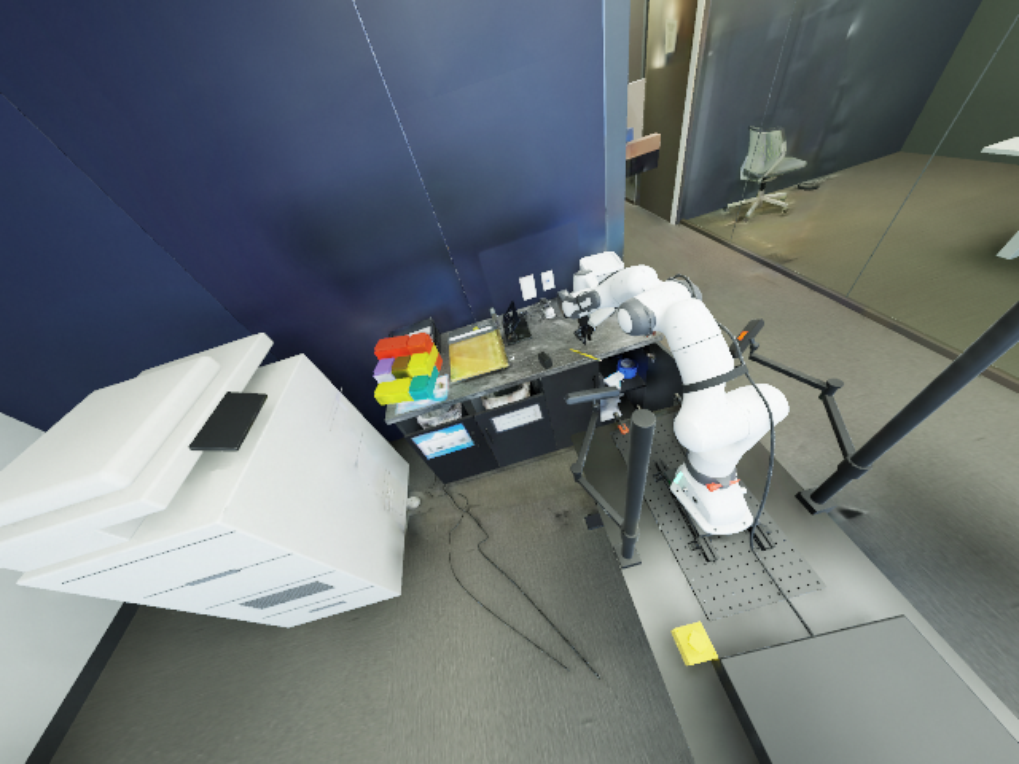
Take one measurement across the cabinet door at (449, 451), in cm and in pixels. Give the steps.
Physical size ≈ 39.4 cm
Edge pixels: (423, 460), (485, 440)
Size in the image = √((485 - 423)² + (460 - 440)²) = 65 px
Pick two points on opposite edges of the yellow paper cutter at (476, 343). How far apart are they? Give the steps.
Physical size ≈ 30.8 cm
Edge pixels: (449, 352), (501, 336)
Size in the image = √((501 - 449)² + (352 - 336)²) = 54 px
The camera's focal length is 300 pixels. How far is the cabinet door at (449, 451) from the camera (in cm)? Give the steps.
Depth = focal length · physical size / size in the image = 300 · 39.4 / 65 = 181.8 cm
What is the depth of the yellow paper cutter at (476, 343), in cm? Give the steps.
Depth = focal length · physical size / size in the image = 300 · 30.8 / 54 = 171.1 cm
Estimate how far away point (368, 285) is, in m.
1.671
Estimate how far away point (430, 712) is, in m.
1.383
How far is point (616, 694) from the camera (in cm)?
128.6
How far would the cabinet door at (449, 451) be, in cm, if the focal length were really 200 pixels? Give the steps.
Depth = focal length · physical size / size in the image = 200 · 39.4 / 65 = 121.2 cm
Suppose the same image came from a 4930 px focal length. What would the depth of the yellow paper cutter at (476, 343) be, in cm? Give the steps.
Depth = focal length · physical size / size in the image = 4930 · 30.8 / 54 = 2811.9 cm
